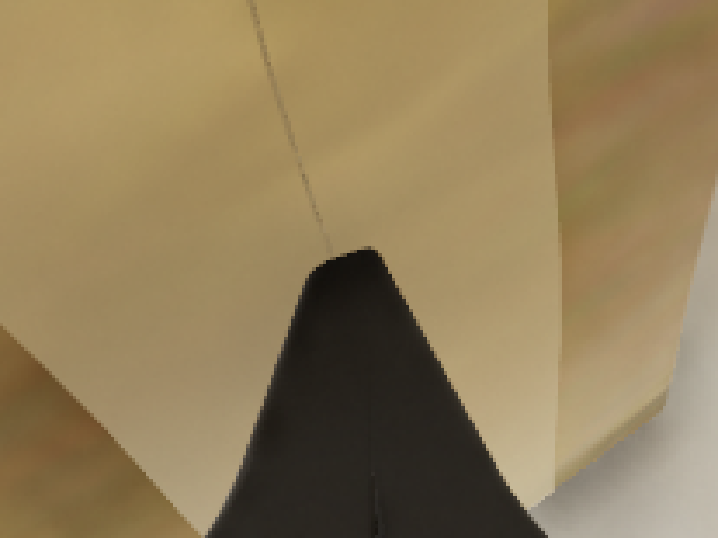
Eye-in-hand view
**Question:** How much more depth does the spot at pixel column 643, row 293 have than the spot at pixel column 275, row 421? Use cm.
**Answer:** 7.0

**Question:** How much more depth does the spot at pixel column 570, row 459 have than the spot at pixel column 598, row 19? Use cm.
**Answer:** 8.7

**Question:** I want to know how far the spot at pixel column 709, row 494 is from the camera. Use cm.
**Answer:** 18.2

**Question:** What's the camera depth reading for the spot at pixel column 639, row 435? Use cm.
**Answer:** 18.8

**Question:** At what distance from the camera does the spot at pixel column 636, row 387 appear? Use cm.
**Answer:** 16.6

